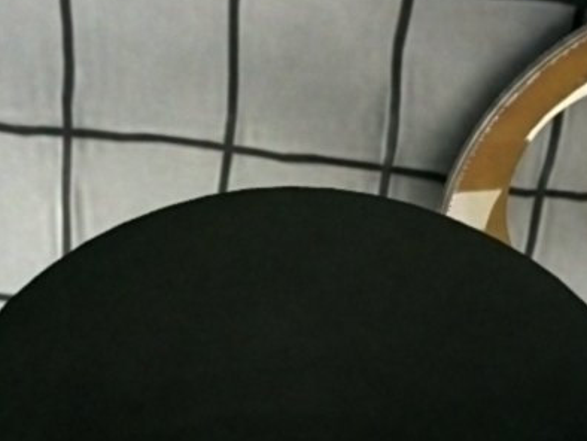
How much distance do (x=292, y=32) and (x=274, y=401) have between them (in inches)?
6.79

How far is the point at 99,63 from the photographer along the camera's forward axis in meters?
0.284

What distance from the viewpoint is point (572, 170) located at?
29.0 centimetres

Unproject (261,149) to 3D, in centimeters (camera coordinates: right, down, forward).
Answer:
(-0.7, -1.6, 29.4)

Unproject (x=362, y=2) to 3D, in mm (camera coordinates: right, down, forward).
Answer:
(15, -46, 271)

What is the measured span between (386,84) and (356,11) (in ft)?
0.059

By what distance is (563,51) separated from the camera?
10.55 inches

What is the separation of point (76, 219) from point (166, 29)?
0.053 metres

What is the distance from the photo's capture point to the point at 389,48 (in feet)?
0.905

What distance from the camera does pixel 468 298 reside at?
0.410 ft

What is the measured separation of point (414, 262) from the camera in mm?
126

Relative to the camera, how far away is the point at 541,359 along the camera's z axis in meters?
0.124

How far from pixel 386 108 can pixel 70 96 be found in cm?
7.1

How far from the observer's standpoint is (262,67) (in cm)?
28.2

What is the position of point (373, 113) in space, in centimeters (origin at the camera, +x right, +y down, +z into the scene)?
(1.8, -2.4, 28.5)

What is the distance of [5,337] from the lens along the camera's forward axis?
129 millimetres
